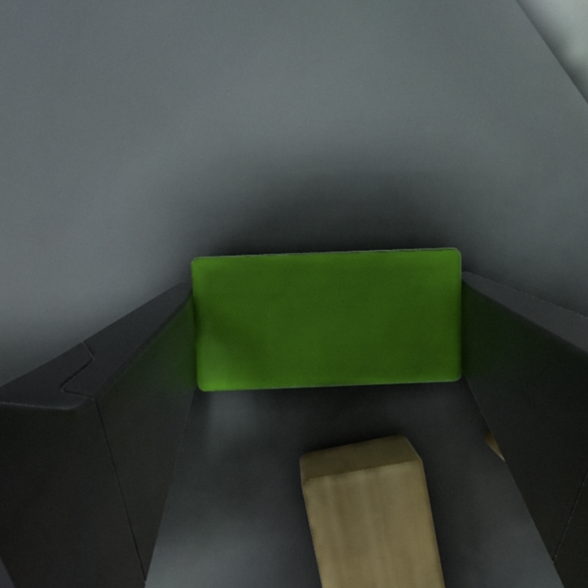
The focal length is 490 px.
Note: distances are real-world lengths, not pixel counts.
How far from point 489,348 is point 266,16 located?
0.09 metres

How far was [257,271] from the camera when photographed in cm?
9.9

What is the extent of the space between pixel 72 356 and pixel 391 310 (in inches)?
2.36

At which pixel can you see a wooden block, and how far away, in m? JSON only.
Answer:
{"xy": [379, 477], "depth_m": 0.104}

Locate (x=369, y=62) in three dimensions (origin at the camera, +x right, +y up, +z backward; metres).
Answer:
(0.017, 0.053, -0.112)

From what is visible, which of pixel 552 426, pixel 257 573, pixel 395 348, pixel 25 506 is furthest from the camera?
pixel 257 573

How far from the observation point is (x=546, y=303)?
0.284 ft

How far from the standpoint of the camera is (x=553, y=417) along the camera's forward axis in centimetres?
7.5

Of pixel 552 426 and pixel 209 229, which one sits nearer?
pixel 552 426

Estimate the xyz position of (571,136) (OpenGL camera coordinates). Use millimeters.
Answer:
(65, 37, -115)

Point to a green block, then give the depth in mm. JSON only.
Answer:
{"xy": [410, 291], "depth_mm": 100}

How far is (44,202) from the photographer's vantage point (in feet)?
0.37

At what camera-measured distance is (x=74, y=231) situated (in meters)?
0.11

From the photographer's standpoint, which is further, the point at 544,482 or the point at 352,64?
the point at 352,64

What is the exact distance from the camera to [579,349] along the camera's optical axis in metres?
0.07

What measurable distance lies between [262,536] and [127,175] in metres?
0.09

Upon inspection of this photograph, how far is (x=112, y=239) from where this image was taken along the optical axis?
0.11 m

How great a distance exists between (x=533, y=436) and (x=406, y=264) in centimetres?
3.9

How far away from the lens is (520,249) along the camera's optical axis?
11.6 centimetres
